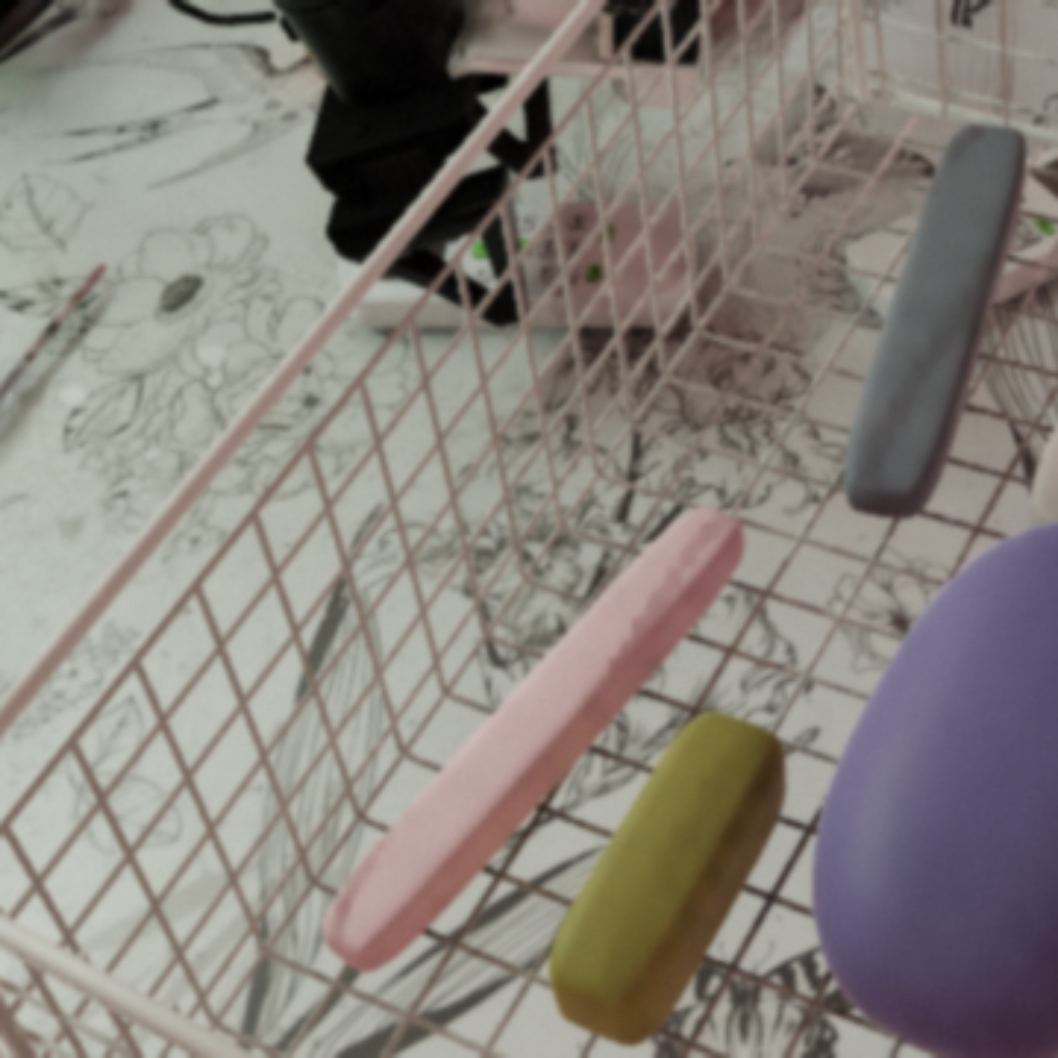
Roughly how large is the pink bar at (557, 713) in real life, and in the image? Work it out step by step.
Real size ≈ 9.5 cm
Edges: (338, 957), (734, 517)
Apparent size = √((734 − 338)² + (957 − 517)²) = 592 px
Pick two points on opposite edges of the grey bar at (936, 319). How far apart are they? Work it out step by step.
Real size ≈ 1.8 cm
Edges: (887, 305), (984, 334)
Apparent size = √((984 − 887)² + (334 − 305)²) = 101 px
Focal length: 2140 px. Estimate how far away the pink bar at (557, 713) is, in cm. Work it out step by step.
Distance from the camera = focal length × real size / apparent size = 2140 × 9.5 / 592 = 34.3 cm
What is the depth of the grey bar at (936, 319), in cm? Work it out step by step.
Distance from the camera = focal length × real size / apparent size = 2140 × 1.8 / 101 = 38.1 cm
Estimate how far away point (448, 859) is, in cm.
30.9
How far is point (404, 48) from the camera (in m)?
0.750
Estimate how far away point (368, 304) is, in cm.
85.2
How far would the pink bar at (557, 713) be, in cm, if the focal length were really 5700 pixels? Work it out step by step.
Distance from the camera = focal length × real size / apparent size = 5700 × 9.5 / 592 = 91.5 cm
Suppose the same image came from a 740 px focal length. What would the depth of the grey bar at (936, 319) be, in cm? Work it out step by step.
Distance from the camera = focal length × real size / apparent size = 740 × 1.8 / 101 = 13.2 cm
